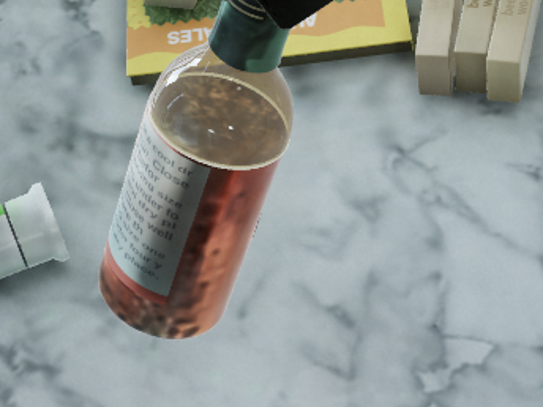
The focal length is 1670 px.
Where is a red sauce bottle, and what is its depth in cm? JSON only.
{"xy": [234, 90], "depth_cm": 54.1}
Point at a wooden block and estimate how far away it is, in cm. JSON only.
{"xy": [513, 43], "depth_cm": 72.0}
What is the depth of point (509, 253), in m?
0.67
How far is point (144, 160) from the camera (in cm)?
56.3
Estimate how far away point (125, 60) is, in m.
0.78
